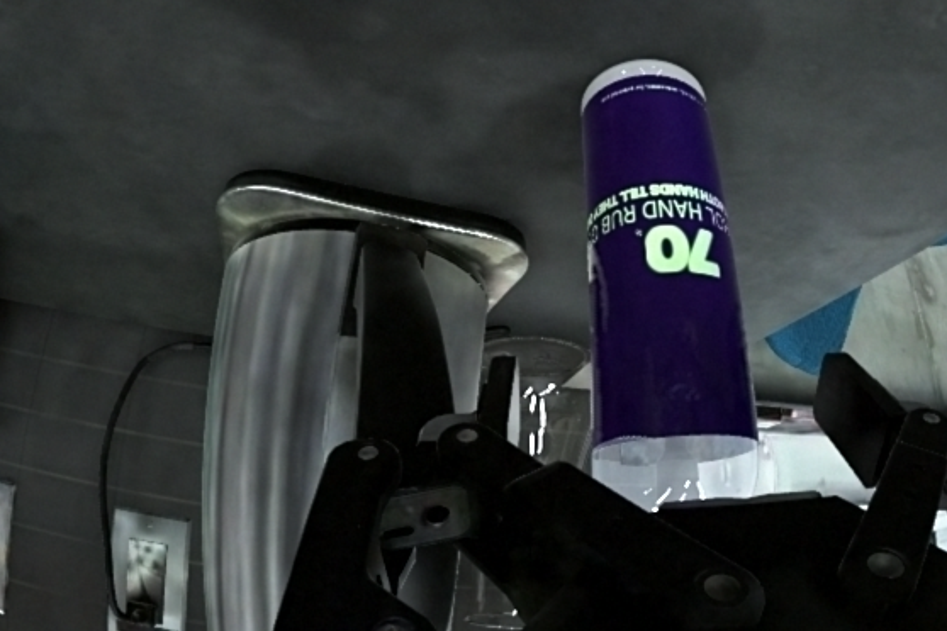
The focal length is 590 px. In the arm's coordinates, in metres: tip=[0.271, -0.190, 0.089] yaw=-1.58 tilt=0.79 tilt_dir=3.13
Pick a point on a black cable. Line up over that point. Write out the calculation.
Black cable: at (155, 353)
Spot straight below the gripper: (640, 103)
Error right in the image ≈ -0.353 m
Error up in the image ≈ -0.219 m
Image right, in the arm's axes = (cos(yaw), sin(yaw)) = (cos(-1.58), sin(-1.58)) = (-0.009, -1.000)
Image up, in the arm's axes = (-sin(yaw), cos(yaw)) = (1.000, -0.009)
Move = error right × image right + error up × image up = -0.353 × (-0.009, -1.000) + (-0.219) × (1.000, -0.009) = (-0.216, 0.355) m
Target = tip + move = (0.271, -0.190) + (-0.216, 0.355) = (0.055, 0.165) m
Distance to move = √((-0.216)² + 0.355²) = 0.416 m
Already lined up (within 0.02 m)? 0.416 ≥ 0.02, so no
